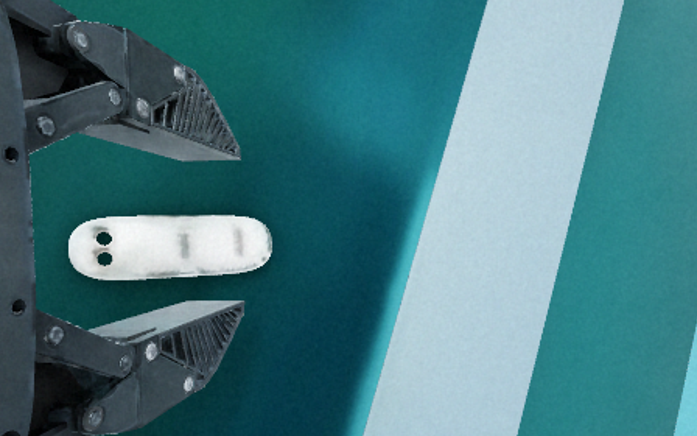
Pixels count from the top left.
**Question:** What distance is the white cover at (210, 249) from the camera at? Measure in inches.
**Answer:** 9.9 in

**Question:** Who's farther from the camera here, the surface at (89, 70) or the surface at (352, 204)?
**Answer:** the surface at (352, 204)

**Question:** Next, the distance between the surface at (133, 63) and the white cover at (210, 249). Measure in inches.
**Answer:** 5.4 in

